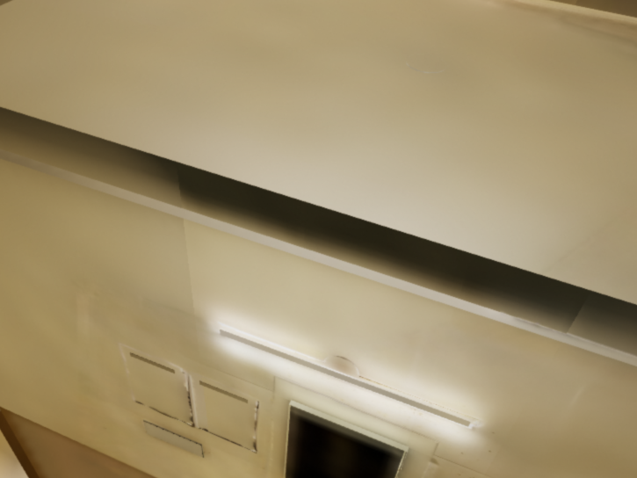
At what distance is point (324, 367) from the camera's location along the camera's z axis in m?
1.29

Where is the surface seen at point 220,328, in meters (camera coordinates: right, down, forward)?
(-0.230, 0.210, 1.357)

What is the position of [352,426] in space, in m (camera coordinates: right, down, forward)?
(0.084, 0.459, 1.402)

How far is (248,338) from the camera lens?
133.9 cm

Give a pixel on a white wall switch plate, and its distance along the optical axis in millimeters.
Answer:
[170,439], 1876 millimeters

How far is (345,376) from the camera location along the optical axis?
1284 millimetres

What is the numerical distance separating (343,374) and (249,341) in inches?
9.22

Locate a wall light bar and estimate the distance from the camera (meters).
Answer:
(380,392), 1.272 meters

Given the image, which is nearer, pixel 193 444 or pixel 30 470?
pixel 193 444

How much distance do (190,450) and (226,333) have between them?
2.369ft

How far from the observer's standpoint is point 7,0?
180.0cm

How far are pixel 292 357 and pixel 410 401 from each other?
0.28m

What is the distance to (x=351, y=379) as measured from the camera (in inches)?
50.50

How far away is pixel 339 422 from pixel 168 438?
29.42 inches

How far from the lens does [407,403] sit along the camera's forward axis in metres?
1.26

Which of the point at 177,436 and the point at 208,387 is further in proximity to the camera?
the point at 177,436

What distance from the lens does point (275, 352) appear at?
4.362ft

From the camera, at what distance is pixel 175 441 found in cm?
187.2

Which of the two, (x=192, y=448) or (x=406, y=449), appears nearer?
(x=406, y=449)
